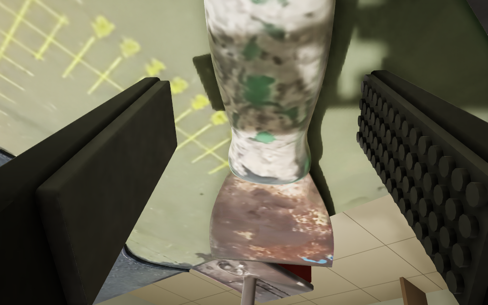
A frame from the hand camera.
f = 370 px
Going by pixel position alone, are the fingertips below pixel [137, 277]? No.
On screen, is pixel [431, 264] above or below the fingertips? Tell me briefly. In the image, pixel [431, 264] is below the fingertips.
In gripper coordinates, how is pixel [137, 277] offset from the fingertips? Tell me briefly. Shift 88 millimetres left, 158 millimetres down and 99 millimetres forward.
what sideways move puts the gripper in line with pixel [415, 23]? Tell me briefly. From here, 42 millimetres right.
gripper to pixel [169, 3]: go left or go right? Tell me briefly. It's left for pixel [169, 3].
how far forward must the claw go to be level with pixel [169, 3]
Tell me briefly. Around 9 millimetres forward.
